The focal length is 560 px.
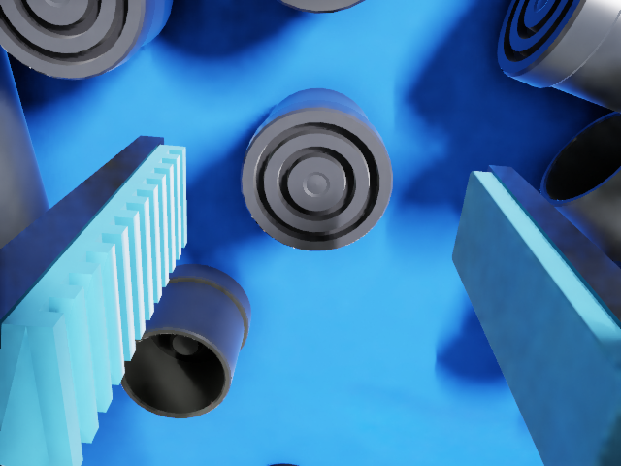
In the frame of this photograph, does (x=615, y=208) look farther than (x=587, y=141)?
No

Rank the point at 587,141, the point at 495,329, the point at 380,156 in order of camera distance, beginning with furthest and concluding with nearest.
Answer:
the point at 587,141 → the point at 380,156 → the point at 495,329

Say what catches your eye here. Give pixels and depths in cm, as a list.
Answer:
- cap (300, 150): 11.8 cm

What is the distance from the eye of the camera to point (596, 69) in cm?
11.0

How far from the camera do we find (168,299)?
0.148 meters

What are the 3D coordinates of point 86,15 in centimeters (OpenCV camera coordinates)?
(-4.3, -4.2, 10.6)

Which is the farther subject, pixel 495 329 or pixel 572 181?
pixel 572 181

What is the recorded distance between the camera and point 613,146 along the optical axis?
0.464 ft

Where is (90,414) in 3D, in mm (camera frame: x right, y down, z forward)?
(-20, 17, 52)

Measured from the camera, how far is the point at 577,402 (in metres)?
0.049

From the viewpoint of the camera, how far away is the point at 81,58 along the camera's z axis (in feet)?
0.364

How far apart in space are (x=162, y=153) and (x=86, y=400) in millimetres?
39

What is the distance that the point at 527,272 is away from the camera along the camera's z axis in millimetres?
61

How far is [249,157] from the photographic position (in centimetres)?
11.7

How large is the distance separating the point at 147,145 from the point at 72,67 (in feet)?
0.136

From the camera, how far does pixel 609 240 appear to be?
5.09 inches

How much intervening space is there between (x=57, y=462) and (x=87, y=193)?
0.029 m
